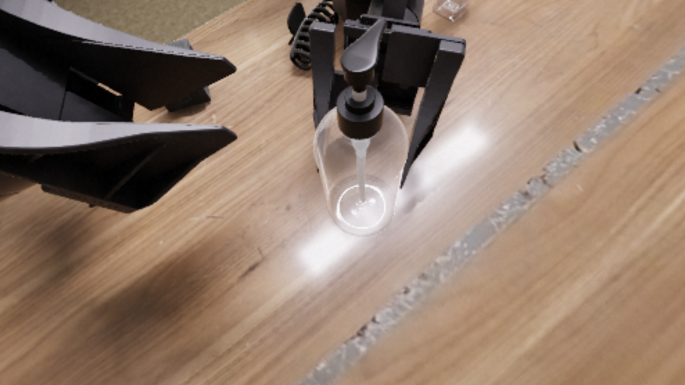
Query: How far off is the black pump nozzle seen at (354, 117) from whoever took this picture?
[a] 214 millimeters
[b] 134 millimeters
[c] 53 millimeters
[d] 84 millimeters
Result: a
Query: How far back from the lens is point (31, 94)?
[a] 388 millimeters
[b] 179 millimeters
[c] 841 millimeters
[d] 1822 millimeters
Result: b
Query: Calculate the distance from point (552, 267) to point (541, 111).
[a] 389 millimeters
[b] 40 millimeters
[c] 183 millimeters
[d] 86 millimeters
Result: c
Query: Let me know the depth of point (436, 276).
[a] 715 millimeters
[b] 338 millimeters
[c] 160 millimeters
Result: b
